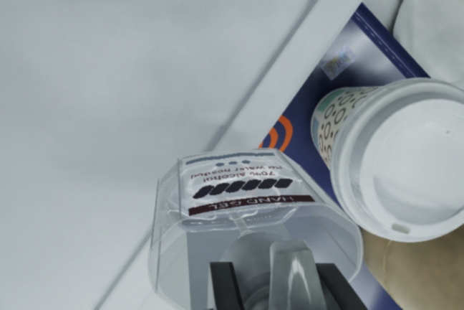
Lateral offset, tool tip to the white cup lid at (387, 191)?
Answer:
The off-center distance of the white cup lid at (387, 191) from the gripper centerline is 8.5 cm right.
How much more must the gripper move forward for its fingers to be level with the white cup lid at (387, 191)?
Answer:
The approach depth from the fingertips to the white cup lid at (387, 191) is about 12.3 cm.
